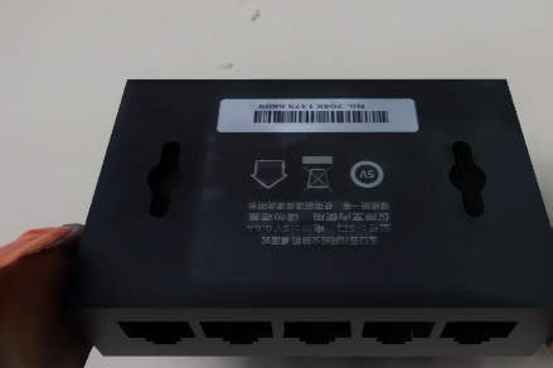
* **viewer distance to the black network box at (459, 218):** 99mm
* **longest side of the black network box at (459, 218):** 82mm
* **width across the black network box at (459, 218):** 56mm
